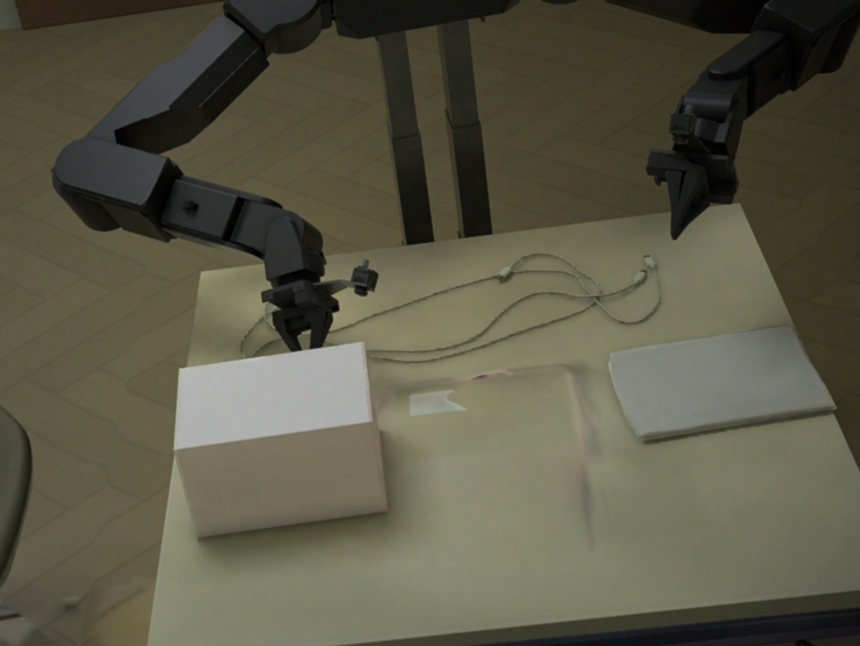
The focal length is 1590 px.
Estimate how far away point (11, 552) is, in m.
2.38
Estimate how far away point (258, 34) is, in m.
2.17
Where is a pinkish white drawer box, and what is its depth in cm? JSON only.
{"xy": [266, 462], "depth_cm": 180.7}
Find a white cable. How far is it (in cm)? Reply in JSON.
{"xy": [638, 279], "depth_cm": 215.8}
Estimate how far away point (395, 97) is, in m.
2.41
